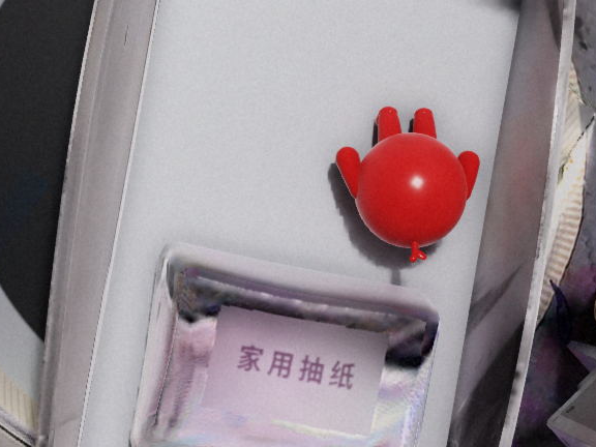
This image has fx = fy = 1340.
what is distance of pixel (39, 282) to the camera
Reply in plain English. Its depth is about 61.2 centimeters.
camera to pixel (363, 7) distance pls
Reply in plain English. Somewhere near 62.4 centimeters.
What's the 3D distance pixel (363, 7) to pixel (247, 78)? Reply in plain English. 6.4 centimeters
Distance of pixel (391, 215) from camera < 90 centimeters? yes
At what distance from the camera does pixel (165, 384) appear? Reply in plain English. 56.0 centimeters.
